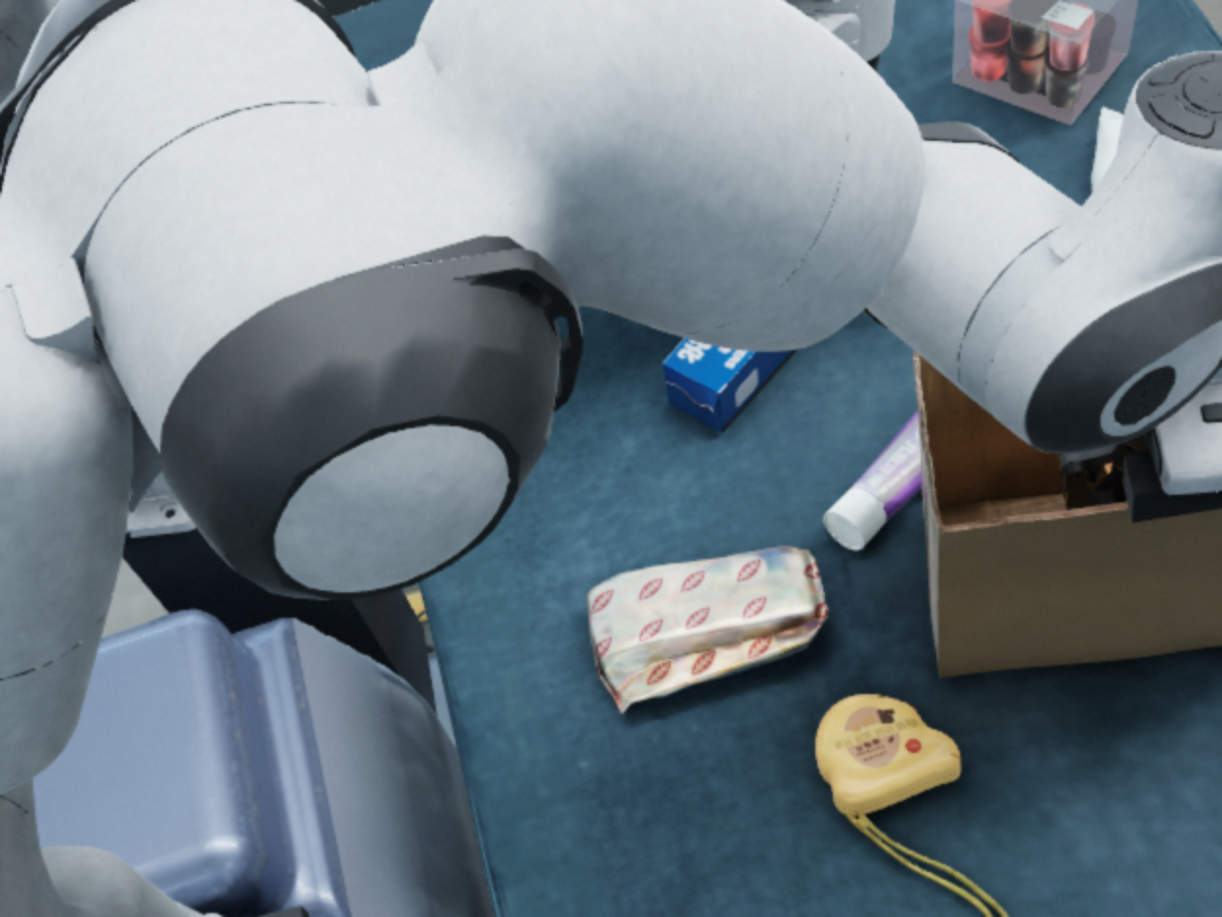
The depth of the red patterned cream packet near column 718, row 622 is 958 millimetres.
Looking at the clear box near column 1031, row 65 and the yellow tape measure near column 863, row 740, the camera sits closer to the yellow tape measure.
Lengthwise, the red patterned cream packet near column 718, row 622 comes in at around 155 millimetres.
